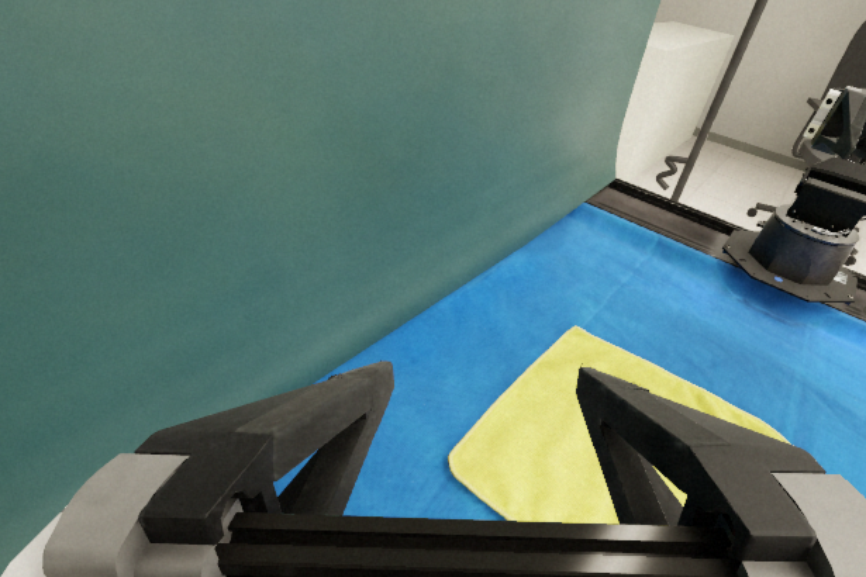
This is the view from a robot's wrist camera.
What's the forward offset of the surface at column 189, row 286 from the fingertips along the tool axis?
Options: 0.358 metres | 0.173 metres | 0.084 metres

0.173 metres

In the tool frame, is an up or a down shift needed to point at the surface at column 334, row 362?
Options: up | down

down

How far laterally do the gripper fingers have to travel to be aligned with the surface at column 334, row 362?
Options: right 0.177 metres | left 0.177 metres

left 0.177 metres

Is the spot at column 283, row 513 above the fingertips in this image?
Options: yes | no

no

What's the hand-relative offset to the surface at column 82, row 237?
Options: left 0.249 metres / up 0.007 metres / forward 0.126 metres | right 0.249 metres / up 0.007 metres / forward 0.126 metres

left 0.249 metres / up 0.007 metres / forward 0.126 metres

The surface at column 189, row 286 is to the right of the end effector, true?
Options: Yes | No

No

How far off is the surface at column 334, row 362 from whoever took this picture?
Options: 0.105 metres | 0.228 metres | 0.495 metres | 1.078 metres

0.495 metres

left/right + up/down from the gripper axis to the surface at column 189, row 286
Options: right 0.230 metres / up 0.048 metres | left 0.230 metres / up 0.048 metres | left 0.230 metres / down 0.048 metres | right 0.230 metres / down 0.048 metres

left 0.230 metres / down 0.048 metres

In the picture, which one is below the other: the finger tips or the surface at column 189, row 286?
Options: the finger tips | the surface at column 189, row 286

the finger tips

